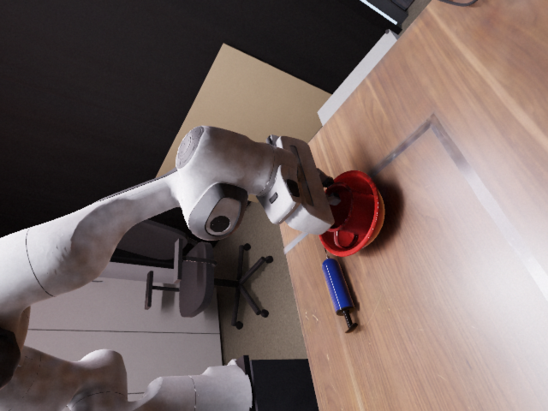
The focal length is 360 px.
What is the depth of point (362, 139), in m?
0.758
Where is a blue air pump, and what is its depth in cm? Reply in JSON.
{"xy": [342, 306], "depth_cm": 66.3}
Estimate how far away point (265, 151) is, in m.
0.571
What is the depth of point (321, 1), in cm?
178.6
